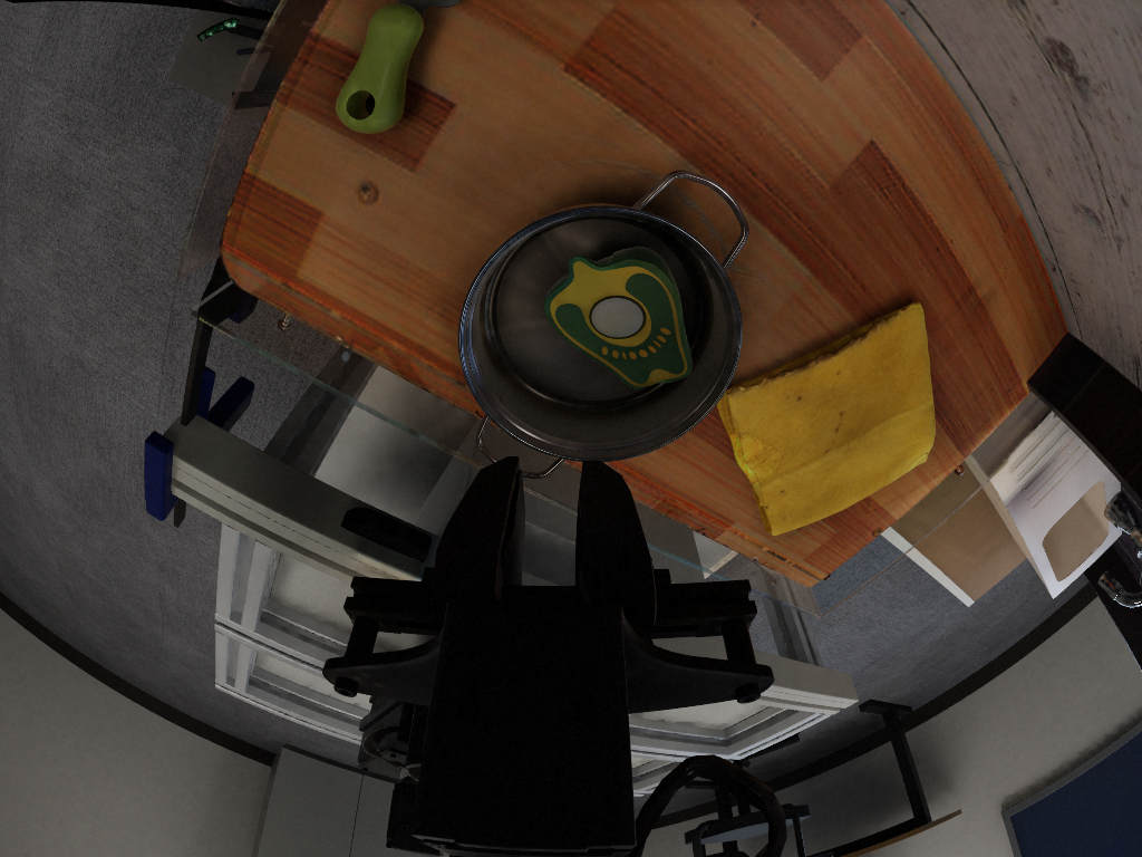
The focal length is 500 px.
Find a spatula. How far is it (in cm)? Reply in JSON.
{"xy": [393, 26], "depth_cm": 11.5}
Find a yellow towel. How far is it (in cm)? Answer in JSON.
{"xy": [831, 452], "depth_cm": 23.4}
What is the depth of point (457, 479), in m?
0.568
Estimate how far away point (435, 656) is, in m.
0.085
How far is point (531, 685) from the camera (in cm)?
6.4
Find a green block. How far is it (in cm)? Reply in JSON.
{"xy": [632, 313], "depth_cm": 17.0}
